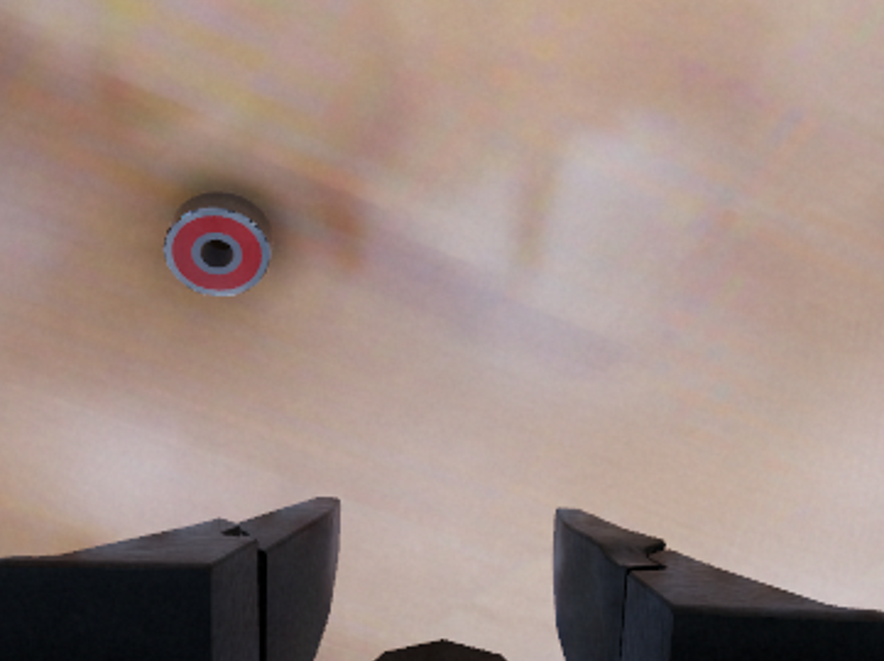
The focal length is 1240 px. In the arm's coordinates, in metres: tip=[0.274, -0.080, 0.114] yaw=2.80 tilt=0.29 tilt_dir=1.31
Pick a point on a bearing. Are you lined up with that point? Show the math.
Bearing: pixel (219, 214)
Going straight down, the gripper lands at: (445, 368)
Offset right in the picture ≈ -0.039 m
Offset up in the picture ≈ 0.040 m
Picture right, in the arm's axes = (cos(yaw), sin(yaw)) = (cos(2.80), sin(2.80)) = (-0.942, 0.335)
Picture up, in the arm's axes = (-sin(yaw), cos(yaw)) = (-0.335, -0.942)
Move = offset right × picture right + offset up × picture up = -0.039 × (-0.942, 0.335) + 0.040 × (-0.335, -0.942) = (0.023, -0.051) m
Target = tip + move = (0.274, -0.080) + (0.023, -0.051) = (0.297, -0.131) m
Length of the move = √(0.023² + (-0.051)²) = 0.056 m
Lined up (within 0.02 m)? 0.056 ≥ 0.02, so no
